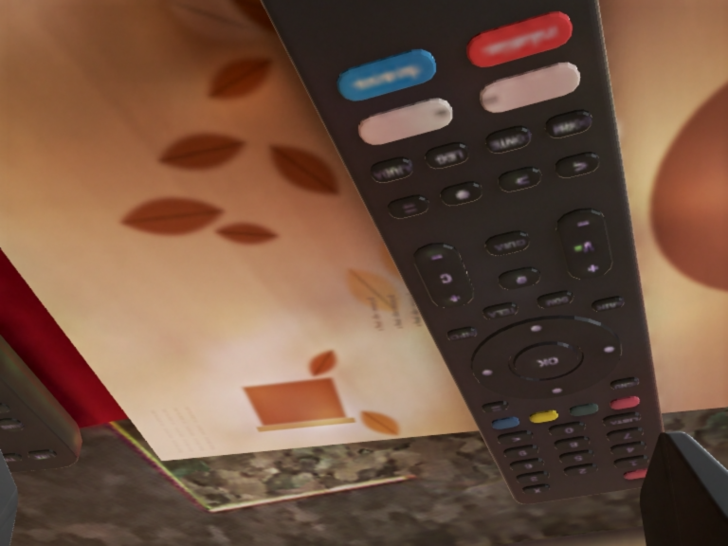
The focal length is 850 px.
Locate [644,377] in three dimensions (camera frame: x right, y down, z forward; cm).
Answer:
(7.0, 2.6, 21.0)

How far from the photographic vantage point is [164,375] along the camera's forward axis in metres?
0.234

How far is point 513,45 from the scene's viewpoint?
0.132m

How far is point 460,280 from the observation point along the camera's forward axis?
0.178m

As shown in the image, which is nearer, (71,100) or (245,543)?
(71,100)

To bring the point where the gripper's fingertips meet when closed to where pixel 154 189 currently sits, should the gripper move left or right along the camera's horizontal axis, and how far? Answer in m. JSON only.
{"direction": "left", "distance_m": 0.040}

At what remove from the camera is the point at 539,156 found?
0.498ft

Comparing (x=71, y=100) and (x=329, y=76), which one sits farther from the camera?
(x=71, y=100)

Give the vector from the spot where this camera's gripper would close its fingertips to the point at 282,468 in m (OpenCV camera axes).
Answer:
(-0.024, 0.046, 0.193)

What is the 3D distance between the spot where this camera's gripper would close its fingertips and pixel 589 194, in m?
0.080

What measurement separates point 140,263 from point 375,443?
122 millimetres

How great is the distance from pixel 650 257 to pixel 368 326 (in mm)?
71

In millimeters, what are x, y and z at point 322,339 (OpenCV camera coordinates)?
(-11, 17, 221)

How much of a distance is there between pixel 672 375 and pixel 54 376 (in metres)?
0.180

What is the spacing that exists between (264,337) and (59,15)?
9.9cm

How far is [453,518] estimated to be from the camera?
332 mm

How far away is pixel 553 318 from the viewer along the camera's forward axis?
0.189m

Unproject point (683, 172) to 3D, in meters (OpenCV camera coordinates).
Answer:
(0.067, -0.021, 0.177)

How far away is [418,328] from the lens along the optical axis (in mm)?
218

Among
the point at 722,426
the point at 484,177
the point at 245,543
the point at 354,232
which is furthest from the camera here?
the point at 245,543

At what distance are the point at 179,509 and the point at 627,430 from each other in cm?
17.9

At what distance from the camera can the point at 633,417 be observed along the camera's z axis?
0.224m

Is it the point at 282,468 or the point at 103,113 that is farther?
the point at 282,468

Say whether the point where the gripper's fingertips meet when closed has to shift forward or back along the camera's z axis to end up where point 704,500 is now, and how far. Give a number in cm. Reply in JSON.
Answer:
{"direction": "back", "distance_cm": 1.8}

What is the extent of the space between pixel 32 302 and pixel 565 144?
0.150m

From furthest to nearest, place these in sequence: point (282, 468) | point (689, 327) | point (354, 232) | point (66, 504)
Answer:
point (66, 504), point (282, 468), point (689, 327), point (354, 232)

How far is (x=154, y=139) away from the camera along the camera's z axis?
0.559 feet
